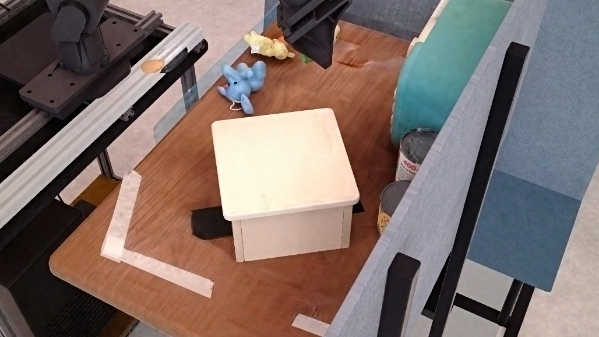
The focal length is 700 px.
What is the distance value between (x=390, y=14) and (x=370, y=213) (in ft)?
1.323

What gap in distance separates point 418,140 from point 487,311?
2.613 feet

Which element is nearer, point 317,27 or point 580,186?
point 317,27

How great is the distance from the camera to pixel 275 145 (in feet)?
2.658

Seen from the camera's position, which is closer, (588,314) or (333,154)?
(333,154)

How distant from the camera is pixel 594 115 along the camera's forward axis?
1061mm

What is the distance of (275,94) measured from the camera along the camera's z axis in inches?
40.08

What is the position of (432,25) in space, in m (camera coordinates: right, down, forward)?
(0.168, -0.181, 0.882)

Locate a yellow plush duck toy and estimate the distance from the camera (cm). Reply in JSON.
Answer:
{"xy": [277, 45], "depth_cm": 105.7}

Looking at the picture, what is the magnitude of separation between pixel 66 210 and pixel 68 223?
0.028 meters

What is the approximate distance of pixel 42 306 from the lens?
110.2 centimetres

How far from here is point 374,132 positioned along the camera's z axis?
96.6cm

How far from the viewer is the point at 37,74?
3.336ft

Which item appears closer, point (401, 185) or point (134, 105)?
point (401, 185)

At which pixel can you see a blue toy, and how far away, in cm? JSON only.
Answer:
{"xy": [239, 77], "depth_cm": 99.0}

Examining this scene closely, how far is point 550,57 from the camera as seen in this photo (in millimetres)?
1051

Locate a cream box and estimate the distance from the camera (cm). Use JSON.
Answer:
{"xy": [294, 161], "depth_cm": 79.3}

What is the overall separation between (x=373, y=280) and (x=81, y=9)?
58.4 centimetres

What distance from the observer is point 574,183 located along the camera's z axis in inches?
44.20

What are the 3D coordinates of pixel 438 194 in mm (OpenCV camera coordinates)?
(129, 24, 647)
